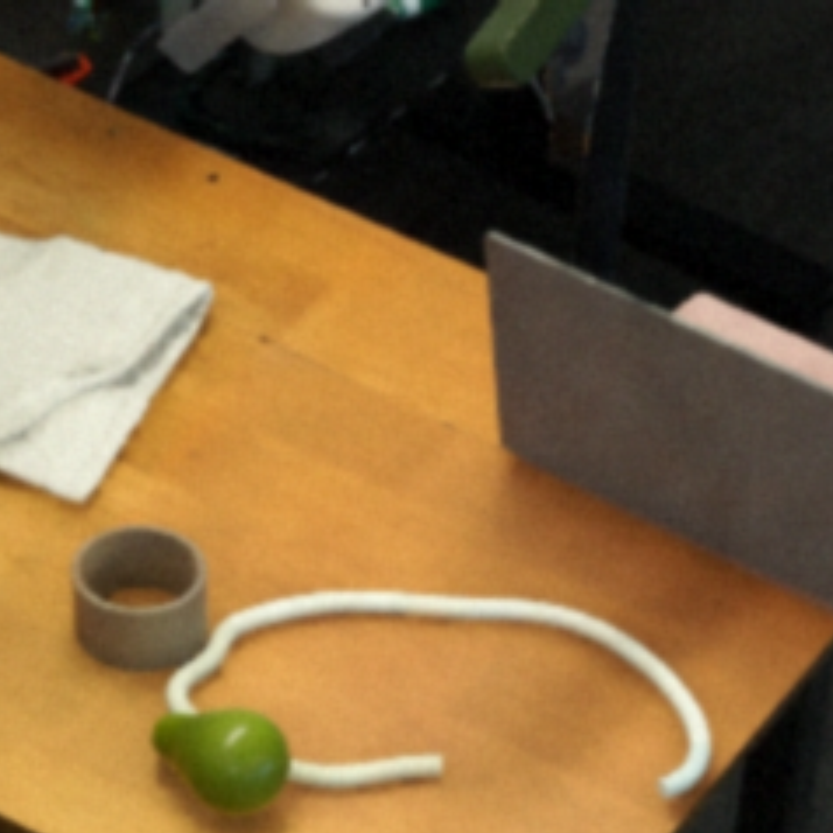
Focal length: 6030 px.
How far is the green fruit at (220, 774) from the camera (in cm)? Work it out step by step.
Real span: about 6.0 cm
Endpoints: (220, 711), (220, 811)
Span in the image = 811 - 711 = 100 px
Distance = focal length * real span / span in the image = 6030 * 6.0 / 100 = 361.8 cm
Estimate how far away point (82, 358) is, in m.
3.909
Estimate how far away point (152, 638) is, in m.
3.710
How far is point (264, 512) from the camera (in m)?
3.843
